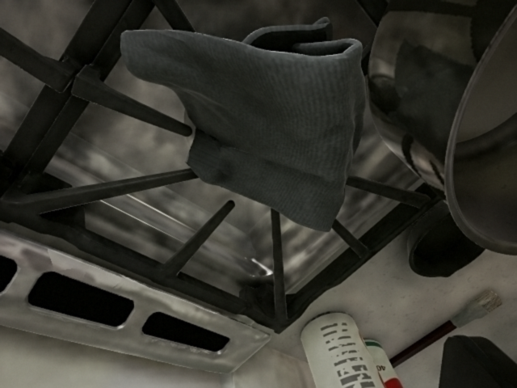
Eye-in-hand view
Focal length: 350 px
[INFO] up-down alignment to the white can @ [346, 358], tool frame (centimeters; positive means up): -20.0
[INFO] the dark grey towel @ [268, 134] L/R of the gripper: right
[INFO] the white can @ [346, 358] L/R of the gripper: right
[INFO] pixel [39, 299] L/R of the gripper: left
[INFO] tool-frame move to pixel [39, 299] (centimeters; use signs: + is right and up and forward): -14.5, -7.4, 16.8
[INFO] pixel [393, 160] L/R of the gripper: right
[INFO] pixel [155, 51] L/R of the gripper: left
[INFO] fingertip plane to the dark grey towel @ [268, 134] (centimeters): 12.2
